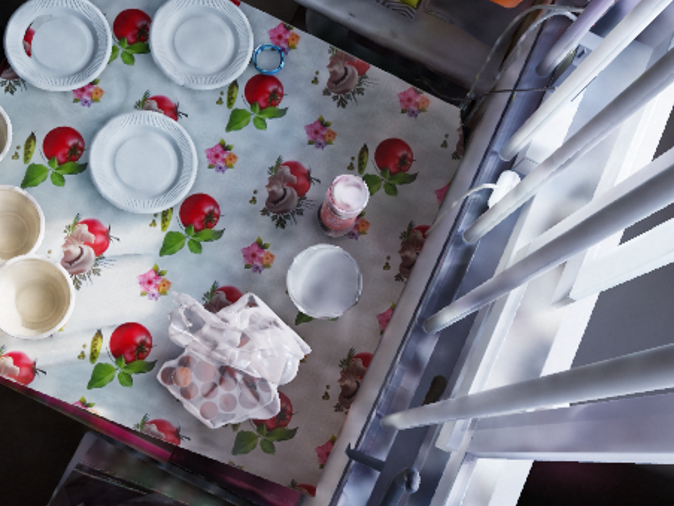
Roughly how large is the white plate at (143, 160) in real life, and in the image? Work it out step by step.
Real size ≈ 18.1 cm
Edge pixels: (88, 161), (196, 161)
Size in the image = 196 - 88 = 108 px
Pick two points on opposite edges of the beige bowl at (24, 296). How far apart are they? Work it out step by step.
Real size ≈ 13.6 cm
Edge pixels: (0, 266), (61, 327)
Size in the image = √((61 - 0)² + (327 - 266)²) = 86 px
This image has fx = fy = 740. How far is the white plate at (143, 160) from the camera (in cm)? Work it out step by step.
Distance from the camera = focal length · real size / size in the image = 740 · 18.1 / 108 = 124.0 cm
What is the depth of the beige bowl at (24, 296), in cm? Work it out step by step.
Distance from the camera = focal length · real size / size in the image = 740 · 13.6 / 86 = 117.0 cm
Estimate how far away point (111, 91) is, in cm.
129.3
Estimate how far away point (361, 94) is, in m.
1.330
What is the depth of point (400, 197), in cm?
131.3
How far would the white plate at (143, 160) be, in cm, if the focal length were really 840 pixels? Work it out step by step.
Distance from the camera = focal length · real size / size in the image = 840 · 18.1 / 108 = 140.8 cm
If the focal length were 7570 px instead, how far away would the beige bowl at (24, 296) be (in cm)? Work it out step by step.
Distance from the camera = focal length · real size / size in the image = 7570 · 13.6 / 86 = 1197.1 cm
